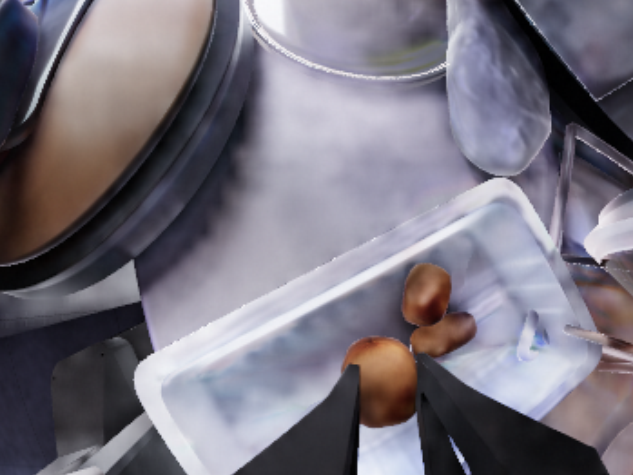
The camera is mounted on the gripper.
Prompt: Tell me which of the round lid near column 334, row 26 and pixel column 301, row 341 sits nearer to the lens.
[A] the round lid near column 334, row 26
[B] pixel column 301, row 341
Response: B

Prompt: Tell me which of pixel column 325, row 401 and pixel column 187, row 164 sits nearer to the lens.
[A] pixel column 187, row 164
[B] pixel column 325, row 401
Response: B

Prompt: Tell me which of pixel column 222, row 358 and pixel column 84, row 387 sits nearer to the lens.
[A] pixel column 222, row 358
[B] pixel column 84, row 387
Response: A

